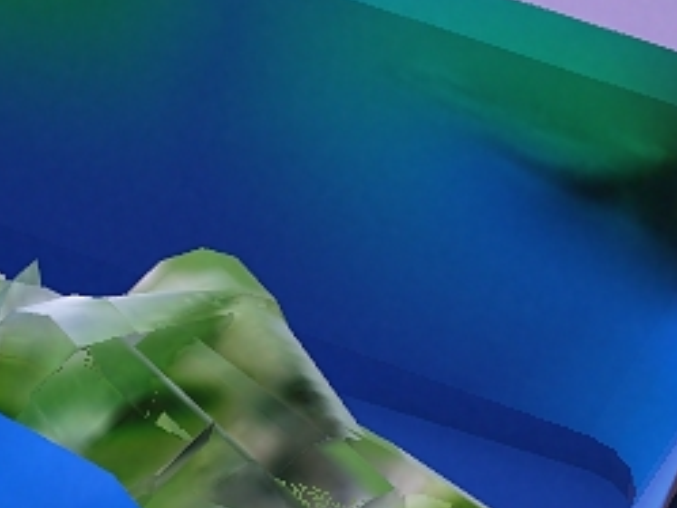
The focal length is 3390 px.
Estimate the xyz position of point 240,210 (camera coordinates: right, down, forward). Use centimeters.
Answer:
(-2.2, -1.0, 76.7)

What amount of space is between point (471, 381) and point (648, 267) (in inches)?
2.04

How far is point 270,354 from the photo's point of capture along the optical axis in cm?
67.5

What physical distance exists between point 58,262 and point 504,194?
4.50 inches

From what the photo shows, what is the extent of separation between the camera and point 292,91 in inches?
29.61

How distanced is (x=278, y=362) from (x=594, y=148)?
9.8 centimetres

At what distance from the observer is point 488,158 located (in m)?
0.74

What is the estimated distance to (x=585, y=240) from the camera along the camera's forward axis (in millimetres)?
737

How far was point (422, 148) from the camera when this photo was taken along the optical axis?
29.32 inches

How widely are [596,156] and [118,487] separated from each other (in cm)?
22.8

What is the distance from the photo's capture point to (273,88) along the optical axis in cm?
75.4

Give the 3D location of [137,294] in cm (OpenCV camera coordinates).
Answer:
(-4.0, 0.8, 67.7)

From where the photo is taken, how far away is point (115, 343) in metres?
0.66

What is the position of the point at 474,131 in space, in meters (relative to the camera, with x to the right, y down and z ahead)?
(0.030, -0.027, 0.739)

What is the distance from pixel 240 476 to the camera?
2.132 feet

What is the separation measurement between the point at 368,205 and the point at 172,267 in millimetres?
77

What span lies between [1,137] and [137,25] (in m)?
0.05

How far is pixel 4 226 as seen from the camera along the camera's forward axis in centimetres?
79.2
